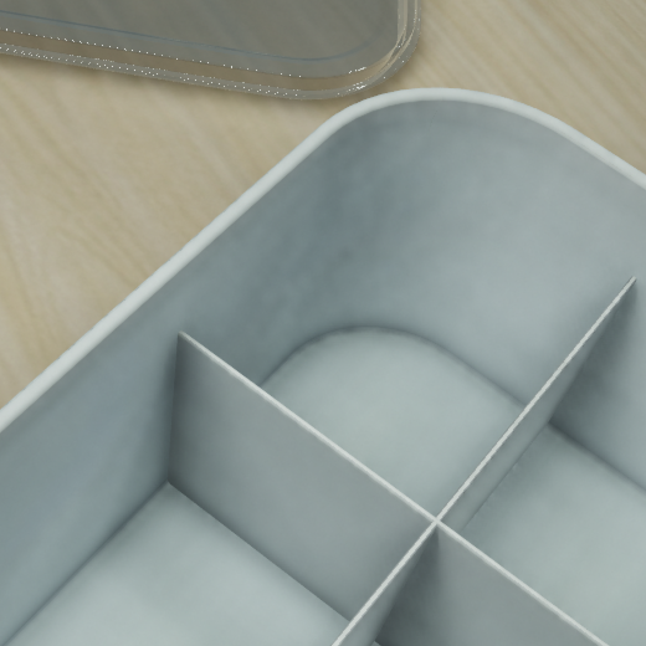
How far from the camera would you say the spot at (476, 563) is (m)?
0.267 m
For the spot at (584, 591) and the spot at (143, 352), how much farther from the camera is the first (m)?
0.053 m
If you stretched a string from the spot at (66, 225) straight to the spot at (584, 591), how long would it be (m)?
0.151 m
